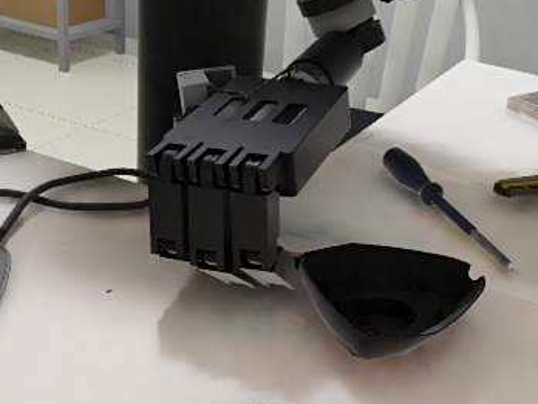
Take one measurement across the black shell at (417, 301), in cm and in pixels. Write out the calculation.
True size: about 13.1 cm
Endpoints: (312, 301), (475, 301)
Apparent size = 475 - 312 = 163 px
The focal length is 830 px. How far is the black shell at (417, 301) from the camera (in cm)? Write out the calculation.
Depth = focal length * true size / apparent size = 830 * 13.1 / 163 = 66.7 cm
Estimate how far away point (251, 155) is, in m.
0.598
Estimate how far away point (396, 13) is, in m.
1.980
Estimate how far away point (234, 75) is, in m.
0.731
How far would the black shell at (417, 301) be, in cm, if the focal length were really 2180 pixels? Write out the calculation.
Depth = focal length * true size / apparent size = 2180 * 13.1 / 163 = 175.2 cm
